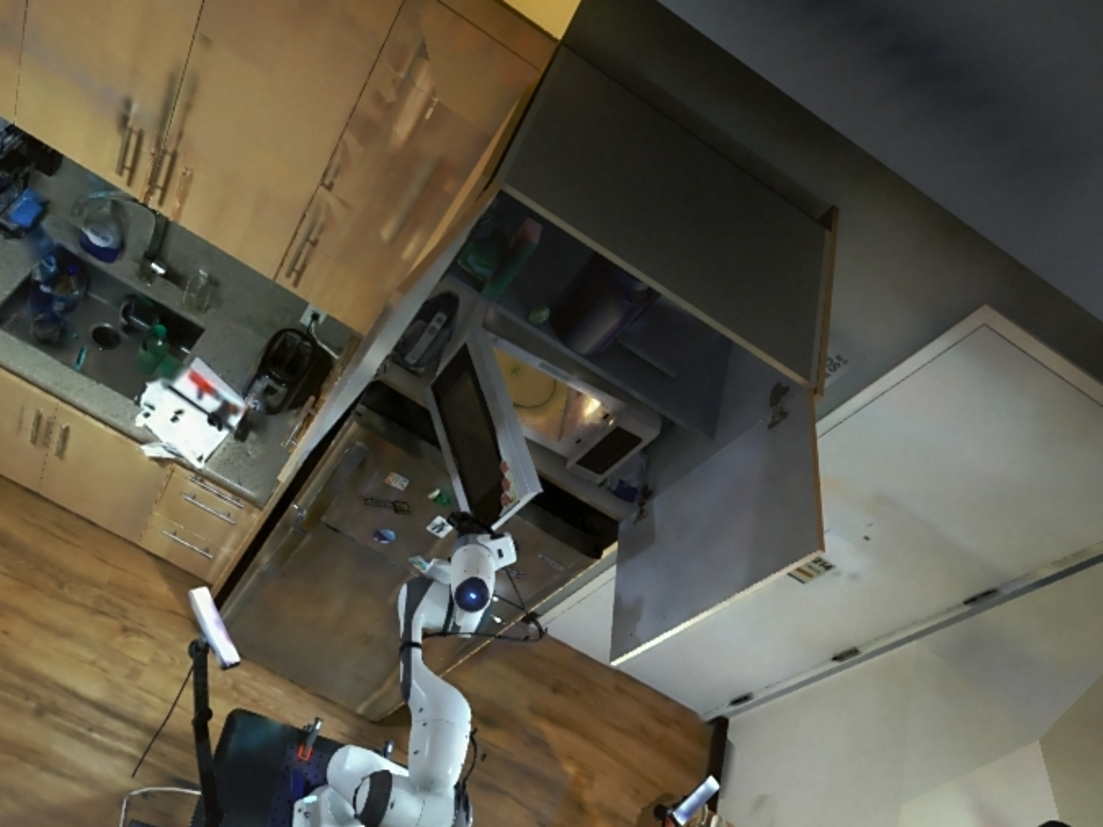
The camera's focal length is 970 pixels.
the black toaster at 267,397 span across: 0.18 m.
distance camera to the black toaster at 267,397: 3.18 m.
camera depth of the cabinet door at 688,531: 2.23 m.
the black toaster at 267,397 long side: 0.31 m.
